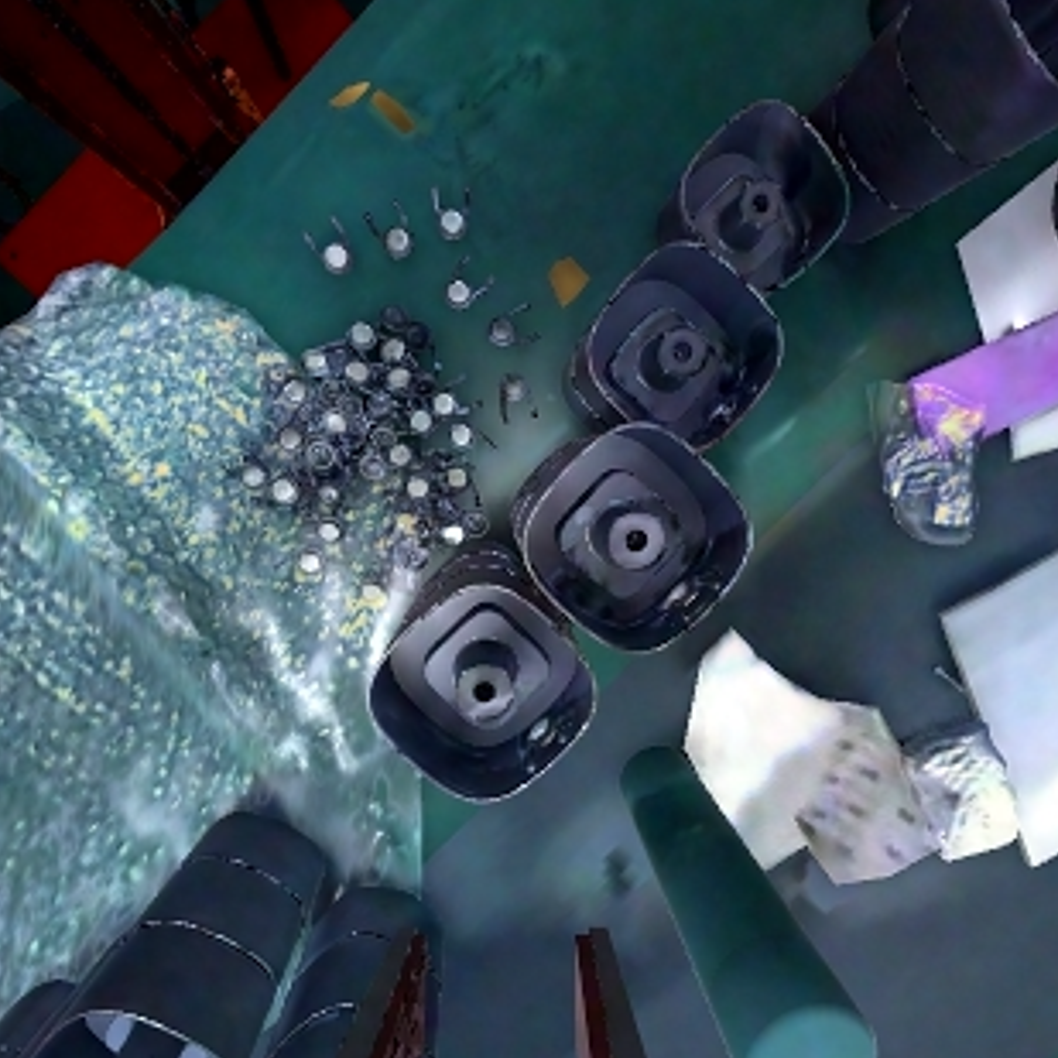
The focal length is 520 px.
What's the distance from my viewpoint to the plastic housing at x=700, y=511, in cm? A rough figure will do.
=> 25 centimeters
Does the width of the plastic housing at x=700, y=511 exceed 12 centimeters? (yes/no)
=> no
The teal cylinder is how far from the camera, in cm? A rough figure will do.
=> 19 centimeters
